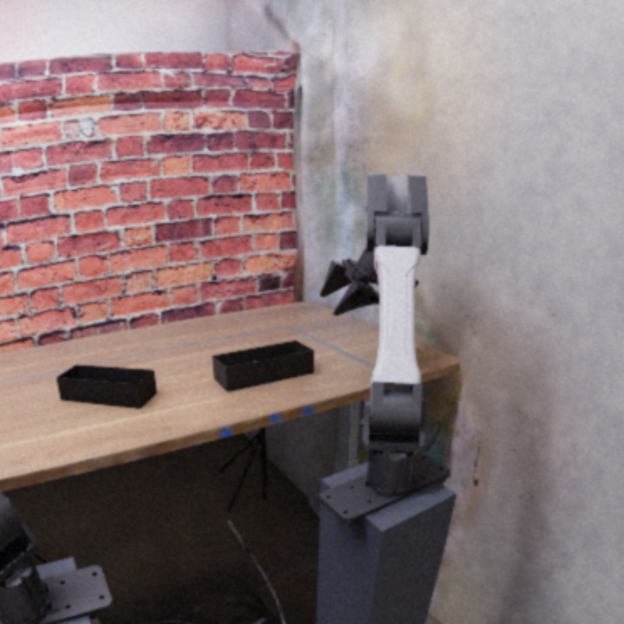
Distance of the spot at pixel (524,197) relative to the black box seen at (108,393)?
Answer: 0.948 m
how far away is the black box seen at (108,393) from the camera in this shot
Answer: 0.862 m
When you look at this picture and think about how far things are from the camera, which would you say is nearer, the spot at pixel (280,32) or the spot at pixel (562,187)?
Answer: the spot at pixel (562,187)
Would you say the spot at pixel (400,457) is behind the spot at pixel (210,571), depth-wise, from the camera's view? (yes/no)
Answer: no
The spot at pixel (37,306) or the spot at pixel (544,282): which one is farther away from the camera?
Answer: the spot at pixel (37,306)
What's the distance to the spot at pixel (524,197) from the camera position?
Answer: 0.924 m
